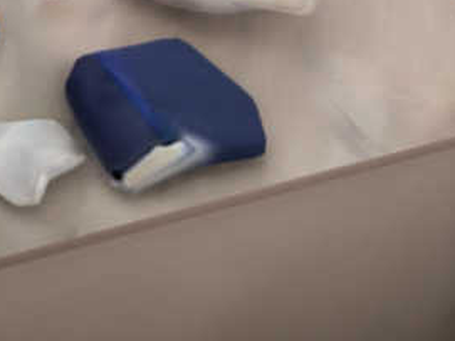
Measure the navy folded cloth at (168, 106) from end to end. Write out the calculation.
Real span ≈ 16.4 cm
Opposite edges: (80, 133), (238, 85)
Apparent span = √((238 − 80)² + (133 − 85)²) = 165 px
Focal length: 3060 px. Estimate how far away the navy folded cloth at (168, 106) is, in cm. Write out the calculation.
Distance = focal length × real span ÷ apparent span = 3060 × 16.4 ÷ 165 = 304.1 cm
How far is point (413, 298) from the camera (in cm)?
321.1
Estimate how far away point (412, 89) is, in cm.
308.3
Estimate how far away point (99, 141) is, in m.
2.972
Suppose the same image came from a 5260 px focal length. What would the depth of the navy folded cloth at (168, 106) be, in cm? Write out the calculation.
Distance = focal length × real span ÷ apparent span = 5260 × 16.4 ÷ 165 = 522.8 cm
